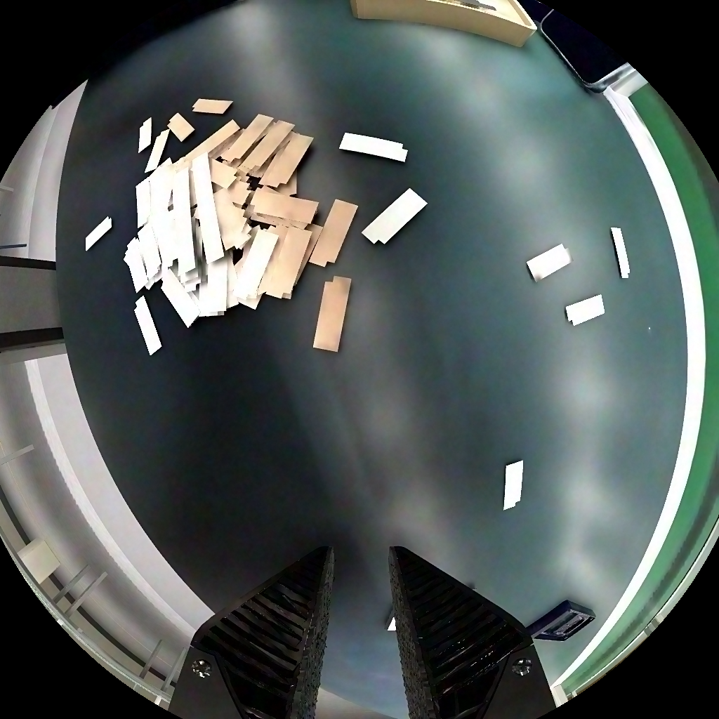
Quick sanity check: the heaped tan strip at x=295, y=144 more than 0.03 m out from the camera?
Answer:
yes
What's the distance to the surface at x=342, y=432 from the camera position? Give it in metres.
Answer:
0.090 m
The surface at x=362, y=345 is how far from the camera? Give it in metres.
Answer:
0.086 m
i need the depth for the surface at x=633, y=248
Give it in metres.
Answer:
0.077 m
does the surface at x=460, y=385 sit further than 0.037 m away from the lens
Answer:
yes
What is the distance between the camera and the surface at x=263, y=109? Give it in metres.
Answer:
0.074 m
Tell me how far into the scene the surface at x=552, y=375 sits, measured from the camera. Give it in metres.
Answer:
0.086 m
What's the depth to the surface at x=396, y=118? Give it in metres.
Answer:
0.074 m
